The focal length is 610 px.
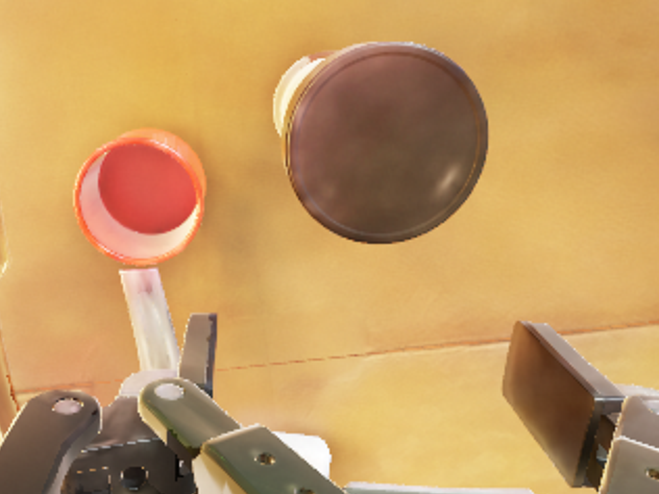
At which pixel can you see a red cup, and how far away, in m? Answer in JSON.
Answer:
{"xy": [140, 180], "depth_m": 0.260}

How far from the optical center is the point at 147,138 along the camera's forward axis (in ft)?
0.73

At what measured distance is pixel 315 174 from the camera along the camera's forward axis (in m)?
0.15

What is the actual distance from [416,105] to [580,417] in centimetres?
7.7

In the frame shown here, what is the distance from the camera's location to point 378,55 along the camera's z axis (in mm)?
149

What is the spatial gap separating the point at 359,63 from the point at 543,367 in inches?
3.25

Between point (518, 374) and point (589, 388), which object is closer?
point (589, 388)

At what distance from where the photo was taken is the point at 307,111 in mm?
150

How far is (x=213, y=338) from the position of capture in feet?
0.46

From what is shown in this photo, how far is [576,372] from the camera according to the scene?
141 mm

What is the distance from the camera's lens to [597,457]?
13.4 centimetres

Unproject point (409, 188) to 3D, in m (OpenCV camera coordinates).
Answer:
(0.019, -0.014, 0.160)

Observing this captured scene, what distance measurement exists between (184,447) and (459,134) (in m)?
0.10

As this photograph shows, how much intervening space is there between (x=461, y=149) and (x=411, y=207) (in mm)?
18

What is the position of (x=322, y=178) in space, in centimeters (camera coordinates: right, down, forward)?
(-0.3, -1.7, 15.6)

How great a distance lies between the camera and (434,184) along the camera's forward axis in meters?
0.16
